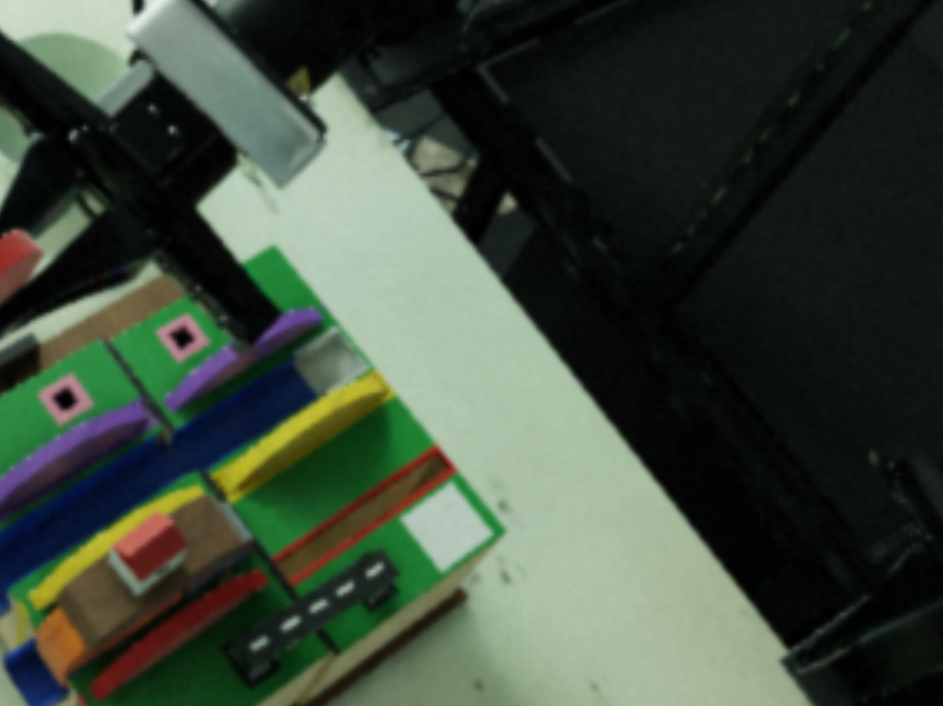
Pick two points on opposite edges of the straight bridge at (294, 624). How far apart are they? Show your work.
Real span: about 10.1 cm
Edge pixels: (237, 662), (391, 562)
Span in pixels = sqrt((391 - 237)^2 + (662 - 562)^2) = 184 px
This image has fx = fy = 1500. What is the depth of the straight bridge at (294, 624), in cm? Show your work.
Distance = focal length * real span / span in pixels = 1500 * 10.1 / 184 = 82.3 cm
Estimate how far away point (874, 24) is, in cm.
82.6
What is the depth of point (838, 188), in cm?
120.1
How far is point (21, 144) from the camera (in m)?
1.093
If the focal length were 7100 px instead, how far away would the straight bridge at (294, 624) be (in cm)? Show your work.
Distance = focal length * real span / span in pixels = 7100 * 10.1 / 184 = 389.7 cm
